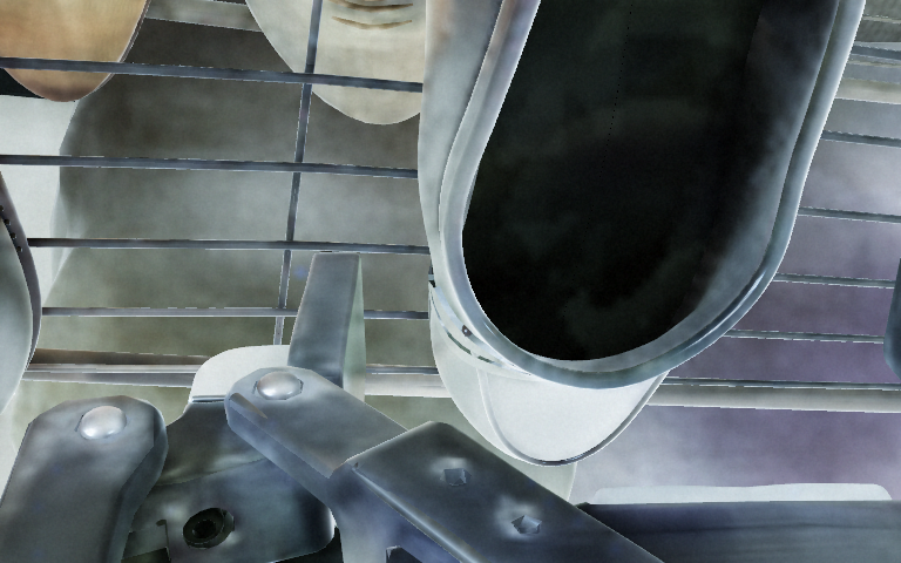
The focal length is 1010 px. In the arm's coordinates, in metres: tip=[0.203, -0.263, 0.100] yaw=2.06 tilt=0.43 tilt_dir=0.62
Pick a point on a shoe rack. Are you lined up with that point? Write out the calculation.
Shoe rack: at (8, 62)
Spot straight below the gripper: (555, 15)
Gap right in the image ≈ -0.131 m
Gap up in the image ≈ -0.023 m
Image right, in the arm's axes = (cos(yaw), sin(yaw)) = (cos(2.06), sin(2.06)) = (-0.470, 0.883)
Image up, in the arm's axes = (-sin(yaw), cos(yaw)) = (-0.883, -0.470)
Move = gap right × image right + gap up × image up = -0.131 × (-0.470, 0.883) + (-0.023) × (-0.883, -0.470) = (0.082, -0.105) m
Target = tip + move = (0.203, -0.263) + (0.082, -0.105) = (0.285, -0.368) m
Length of the move = √(0.082² + (-0.105)²) = 0.133 m
Lined up (within 0.02 m)? 0.133 ≥ 0.02, so no
